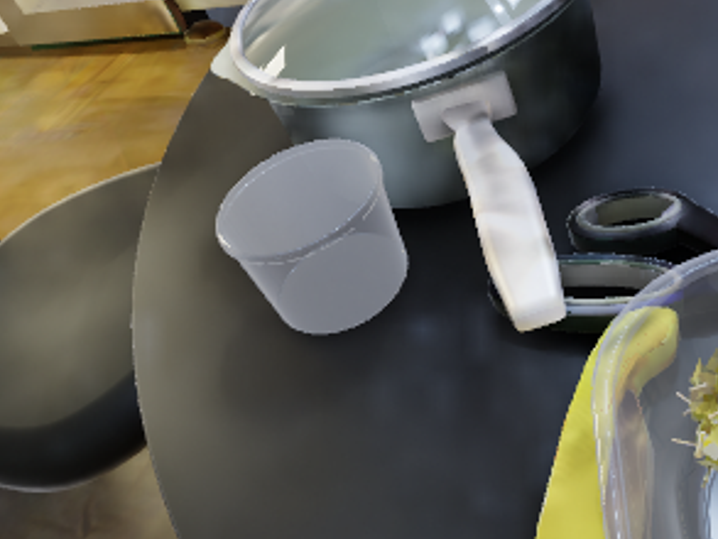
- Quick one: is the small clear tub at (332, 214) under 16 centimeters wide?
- Yes
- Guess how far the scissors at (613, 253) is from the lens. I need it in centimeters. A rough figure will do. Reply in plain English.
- Somewhere near 37 centimeters.
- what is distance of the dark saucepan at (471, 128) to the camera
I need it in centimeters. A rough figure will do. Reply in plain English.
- Somewhere near 36 centimeters.
